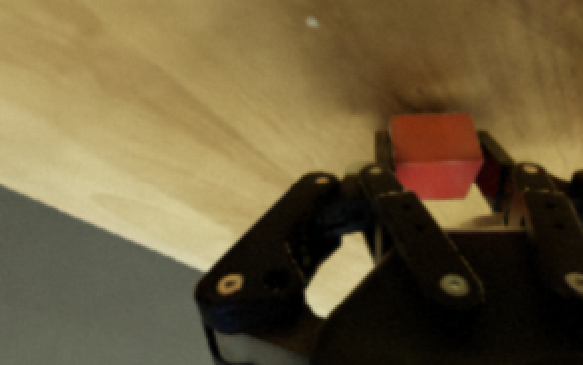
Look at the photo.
Please identify which of point x=554, y=135 and the red block seen at x=439, y=155 is nearest the camera. red block seen at x=439, y=155
Between point x=514, y=94 and point x=137, y=306, what's closest to the camera? point x=514, y=94
Work out how far the red block seen at x=439, y=155 is from point x=514, y=94. In inches, please. Leave out the unit. 2.2
Tell me whether point x=108, y=362 is closer to the camera than point x=389, y=82. No
From where this photo was taken, how far away is point x=385, y=120? In inches, please. Leave out the unit. 6.7
